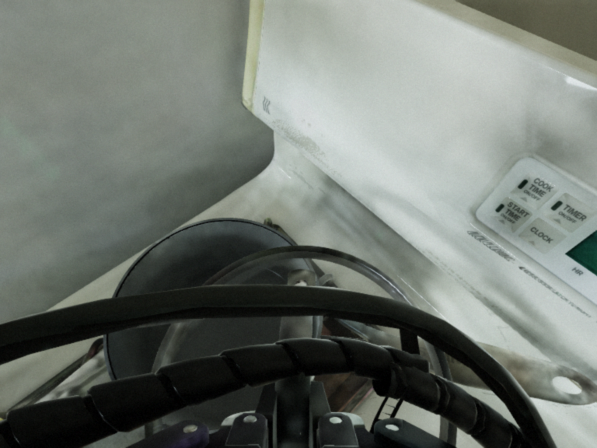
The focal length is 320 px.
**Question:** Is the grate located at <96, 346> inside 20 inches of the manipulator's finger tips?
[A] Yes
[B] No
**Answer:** [A]

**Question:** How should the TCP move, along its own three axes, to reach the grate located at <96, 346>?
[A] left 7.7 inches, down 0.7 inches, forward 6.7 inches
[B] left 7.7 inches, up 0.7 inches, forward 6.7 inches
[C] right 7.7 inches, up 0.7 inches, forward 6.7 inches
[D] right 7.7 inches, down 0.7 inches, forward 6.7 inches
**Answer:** [A]

